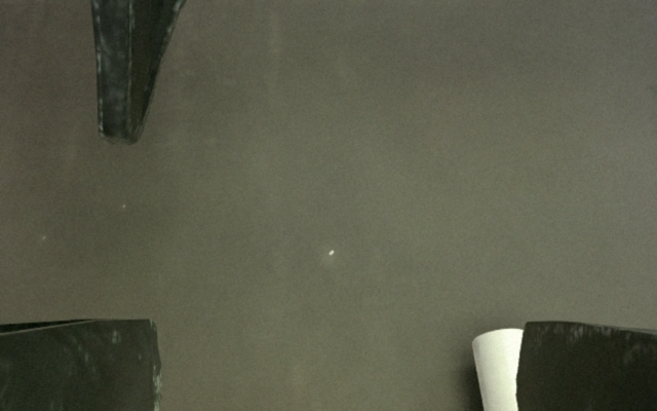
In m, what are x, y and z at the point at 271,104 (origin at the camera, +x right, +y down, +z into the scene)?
(-0.019, -0.033, 0.257)

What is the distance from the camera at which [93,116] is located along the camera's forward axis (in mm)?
251

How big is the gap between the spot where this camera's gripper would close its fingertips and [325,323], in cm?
12.2

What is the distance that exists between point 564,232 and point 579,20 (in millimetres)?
88

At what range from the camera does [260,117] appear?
254 mm

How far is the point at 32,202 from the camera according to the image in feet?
0.772

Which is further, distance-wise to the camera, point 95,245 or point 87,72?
point 87,72

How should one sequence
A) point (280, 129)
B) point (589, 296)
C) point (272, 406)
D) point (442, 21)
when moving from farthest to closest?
point (442, 21), point (280, 129), point (589, 296), point (272, 406)

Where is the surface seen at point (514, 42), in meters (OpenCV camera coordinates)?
(0.065, -0.057, 0.275)

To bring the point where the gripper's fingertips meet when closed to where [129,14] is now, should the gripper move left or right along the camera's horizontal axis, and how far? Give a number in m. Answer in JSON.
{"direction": "left", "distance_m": 0.033}

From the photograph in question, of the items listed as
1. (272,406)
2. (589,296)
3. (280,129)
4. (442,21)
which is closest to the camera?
(272,406)

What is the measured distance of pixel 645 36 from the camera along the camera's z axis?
0.918ft

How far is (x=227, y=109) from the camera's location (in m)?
0.255

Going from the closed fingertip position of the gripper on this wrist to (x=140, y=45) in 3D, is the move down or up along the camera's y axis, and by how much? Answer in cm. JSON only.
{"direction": "up", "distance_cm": 4.1}

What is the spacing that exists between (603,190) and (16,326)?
0.216 m

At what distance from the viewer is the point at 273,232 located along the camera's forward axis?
0.235m

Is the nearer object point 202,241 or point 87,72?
point 202,241

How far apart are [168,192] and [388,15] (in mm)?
102

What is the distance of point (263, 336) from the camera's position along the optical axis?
219 millimetres

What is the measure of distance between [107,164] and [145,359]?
0.503 feet

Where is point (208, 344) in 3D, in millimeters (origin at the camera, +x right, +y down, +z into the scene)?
(-33, 38, 217)

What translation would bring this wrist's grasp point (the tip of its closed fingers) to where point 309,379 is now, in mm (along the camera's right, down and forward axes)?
(-6, 35, 113)

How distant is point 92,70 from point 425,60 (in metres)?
0.112

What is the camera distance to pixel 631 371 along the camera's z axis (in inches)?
2.62

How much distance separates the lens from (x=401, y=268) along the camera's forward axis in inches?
9.10

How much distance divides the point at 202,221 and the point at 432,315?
73mm

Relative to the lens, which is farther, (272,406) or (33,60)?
(33,60)
